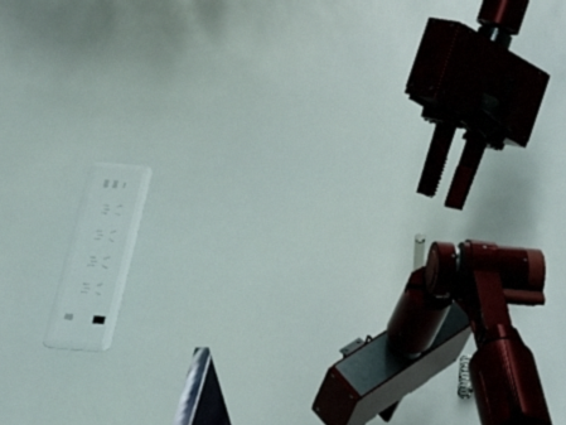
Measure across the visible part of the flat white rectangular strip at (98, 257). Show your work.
True span ~ 7.4 cm
Edges: (67, 249), (129, 265)
Apparent span = sqrt((129 - 67)**2 + (265 - 249)**2) = 64 px
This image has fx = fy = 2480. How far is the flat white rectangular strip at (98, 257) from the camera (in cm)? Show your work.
Depth = focal length * true span / apparent span = 2480 * 7.4 / 64 = 286.8 cm
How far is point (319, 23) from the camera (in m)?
3.04
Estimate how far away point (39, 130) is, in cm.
288.8
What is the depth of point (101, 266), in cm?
272.4
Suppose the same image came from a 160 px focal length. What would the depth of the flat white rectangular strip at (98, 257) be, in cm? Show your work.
Depth = focal length * true span / apparent span = 160 * 7.4 / 64 = 18.5 cm
